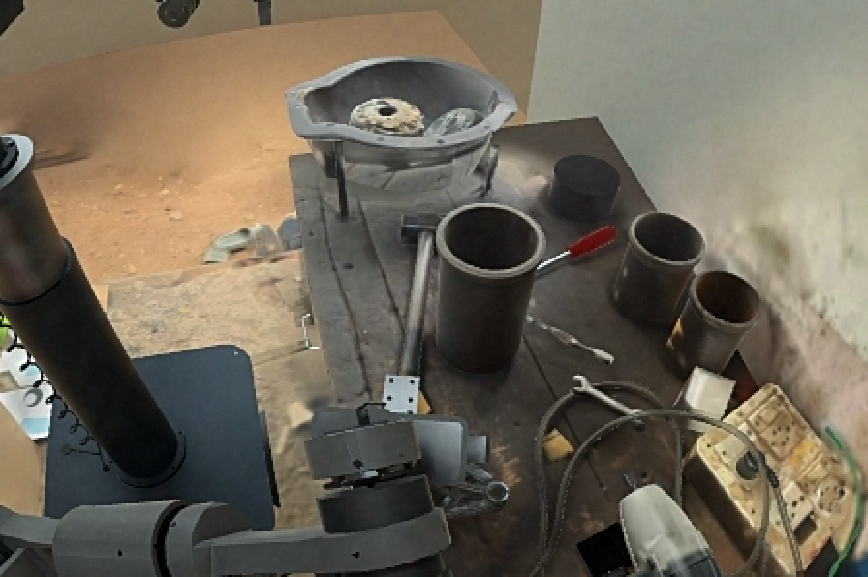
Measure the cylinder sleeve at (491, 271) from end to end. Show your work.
Real size ≈ 21.1 cm
Endpoints: (491, 203), (491, 371)
Size in the image = 371 - 203 = 168 px
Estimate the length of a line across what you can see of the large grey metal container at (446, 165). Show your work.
Real size ≈ 32.2 cm
Endpoints: (314, 155), (505, 87)
Size in the image = √((505 - 314)² + (155 - 87)²) = 203 px
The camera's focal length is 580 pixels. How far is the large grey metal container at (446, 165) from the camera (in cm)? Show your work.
Depth = focal length × real size / size in the image = 580 × 32.2 / 203 = 92.0 cm
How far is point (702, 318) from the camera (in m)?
0.66
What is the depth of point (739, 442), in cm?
57.7
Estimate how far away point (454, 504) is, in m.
0.53
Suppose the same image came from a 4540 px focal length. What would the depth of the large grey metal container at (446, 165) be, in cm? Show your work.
Depth = focal length × real size / size in the image = 4540 × 32.2 / 203 = 720.1 cm
